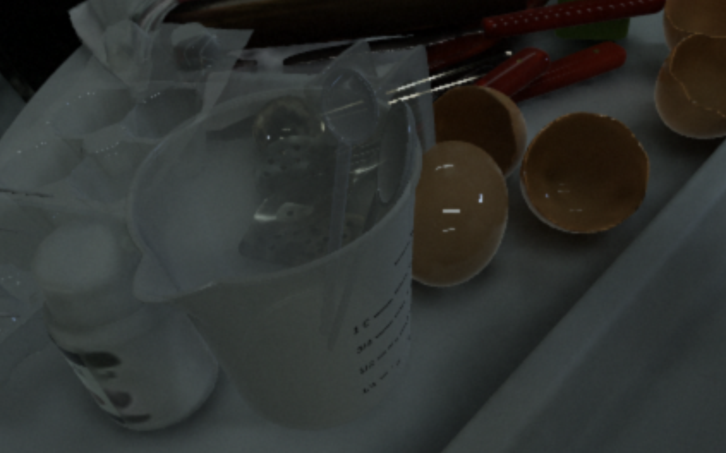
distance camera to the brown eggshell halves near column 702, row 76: 31 centimeters
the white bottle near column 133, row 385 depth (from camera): 20 centimeters
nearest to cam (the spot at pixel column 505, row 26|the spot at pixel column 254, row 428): the spot at pixel column 254, row 428
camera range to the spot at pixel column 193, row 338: 21 centimeters
